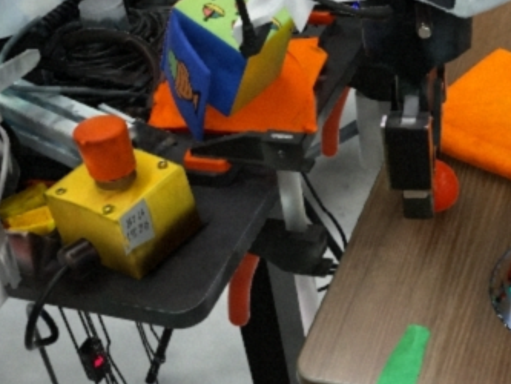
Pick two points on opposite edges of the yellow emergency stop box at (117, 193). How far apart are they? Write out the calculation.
Physical size: about 9.8 cm
Endpoints: (63, 242), (160, 156)
Size in pixels = sqrt((160 - 63)^2 + (242 - 156)^2) = 130 px
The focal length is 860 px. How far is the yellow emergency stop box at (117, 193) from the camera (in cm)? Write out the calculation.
Distance = focal length * physical size / size in pixels = 860 * 9.8 / 130 = 64.8 cm
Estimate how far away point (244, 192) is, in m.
0.692
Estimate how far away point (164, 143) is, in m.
0.727
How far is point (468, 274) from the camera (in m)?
0.606
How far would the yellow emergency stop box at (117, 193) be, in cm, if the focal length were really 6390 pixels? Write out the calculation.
Distance = focal length * physical size / size in pixels = 6390 * 9.8 / 130 = 481.7 cm
